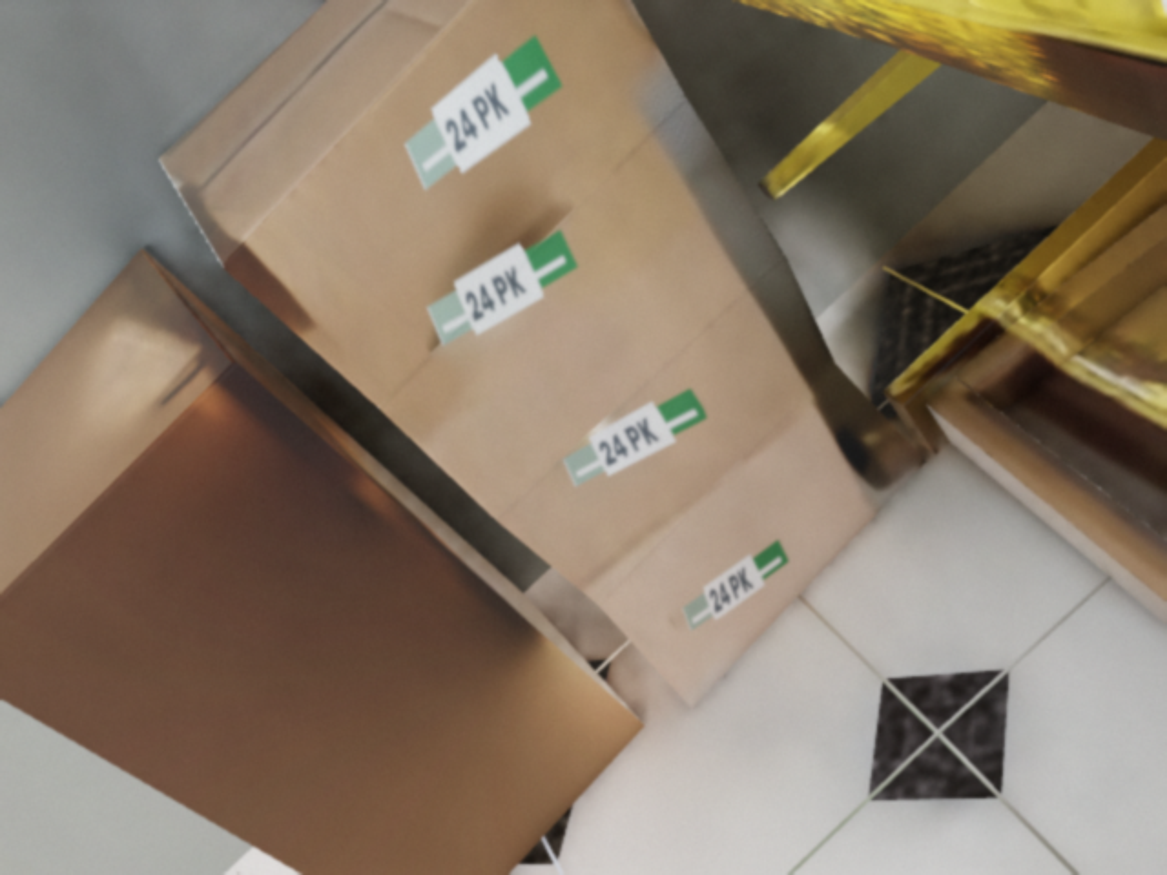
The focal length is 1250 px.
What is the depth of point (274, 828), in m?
1.089
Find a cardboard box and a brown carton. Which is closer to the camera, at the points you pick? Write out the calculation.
Cardboard box: pixel (764, 341), depth ≈ 113.7 cm
Brown carton: pixel (150, 597), depth ≈ 96.0 cm
Compare the depths: 96.0 < 113.7
Closer: brown carton
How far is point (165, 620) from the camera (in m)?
0.973
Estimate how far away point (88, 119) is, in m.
1.089
